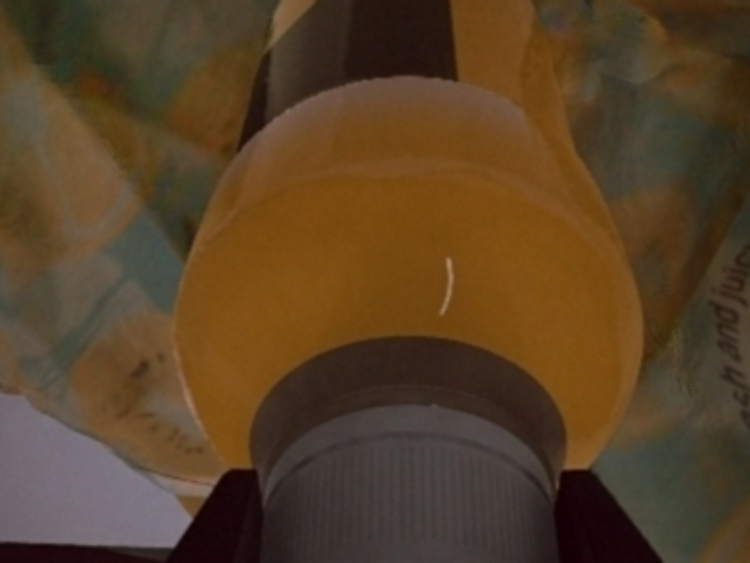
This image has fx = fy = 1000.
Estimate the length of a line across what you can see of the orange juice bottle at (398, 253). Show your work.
Actual span ≈ 5.1 cm
Opposite edges: (189, 253), (624, 253)
Apparent span = 624 − 189 = 435 px
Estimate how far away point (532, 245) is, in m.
0.108
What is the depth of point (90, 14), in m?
0.197
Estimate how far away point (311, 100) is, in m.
0.128
